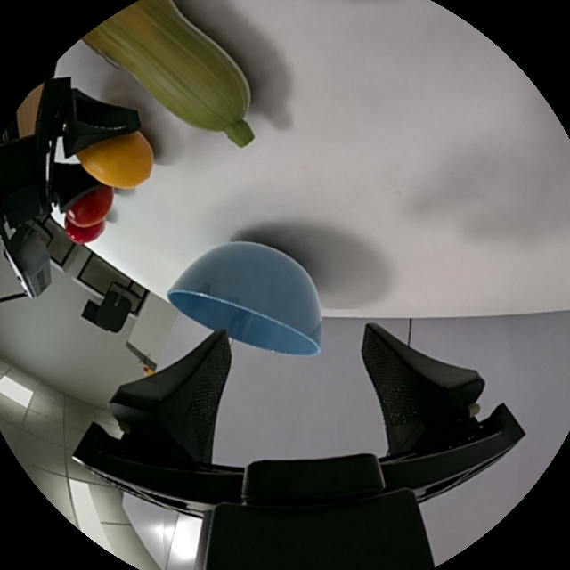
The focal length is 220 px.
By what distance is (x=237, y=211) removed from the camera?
0.225m

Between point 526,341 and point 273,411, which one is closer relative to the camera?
point 526,341

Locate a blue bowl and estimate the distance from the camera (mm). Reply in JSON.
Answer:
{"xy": [271, 289], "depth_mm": 191}

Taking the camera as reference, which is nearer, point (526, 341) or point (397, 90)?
point (397, 90)

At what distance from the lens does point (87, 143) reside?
86mm

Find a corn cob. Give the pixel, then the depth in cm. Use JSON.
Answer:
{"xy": [188, 85], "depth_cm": 7.2}

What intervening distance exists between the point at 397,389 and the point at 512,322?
33.4cm

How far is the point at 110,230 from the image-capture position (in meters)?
0.355

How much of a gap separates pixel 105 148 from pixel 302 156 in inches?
6.44

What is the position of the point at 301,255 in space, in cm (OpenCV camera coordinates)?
(2.0, -3.6, 26.5)

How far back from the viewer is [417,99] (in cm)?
8.0

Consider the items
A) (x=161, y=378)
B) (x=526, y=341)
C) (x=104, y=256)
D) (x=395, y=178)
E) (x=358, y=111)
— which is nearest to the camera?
(x=161, y=378)

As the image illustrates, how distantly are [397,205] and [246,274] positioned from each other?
0.143 metres

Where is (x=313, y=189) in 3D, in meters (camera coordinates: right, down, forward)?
(0.024, -0.081, 0.173)

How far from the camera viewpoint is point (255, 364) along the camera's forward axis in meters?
0.460

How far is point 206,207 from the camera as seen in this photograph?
0.232m

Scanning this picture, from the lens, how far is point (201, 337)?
2.071ft

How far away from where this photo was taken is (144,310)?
1.256 metres

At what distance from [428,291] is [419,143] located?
200 millimetres
